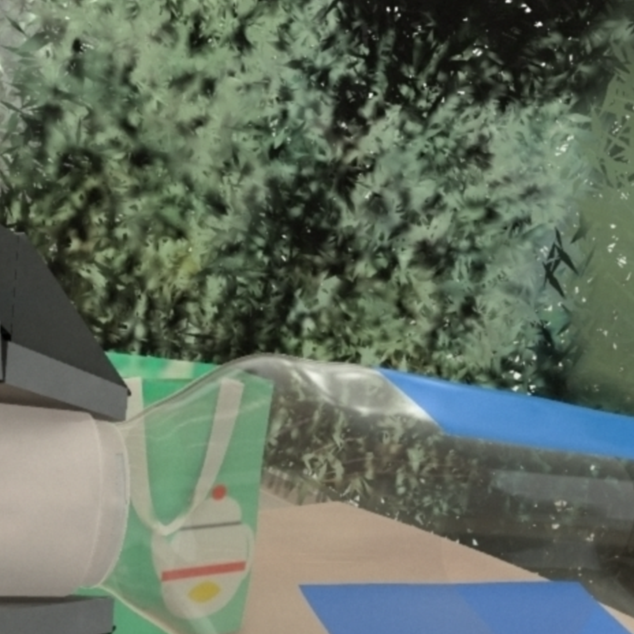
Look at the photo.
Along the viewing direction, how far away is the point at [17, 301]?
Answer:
about 133 millimetres
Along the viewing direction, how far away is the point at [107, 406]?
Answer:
about 155 millimetres
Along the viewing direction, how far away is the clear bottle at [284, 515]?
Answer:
about 143 millimetres
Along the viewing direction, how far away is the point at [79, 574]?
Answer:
about 142 millimetres
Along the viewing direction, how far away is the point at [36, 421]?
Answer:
about 144 millimetres
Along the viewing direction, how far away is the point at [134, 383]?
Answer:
about 750 millimetres
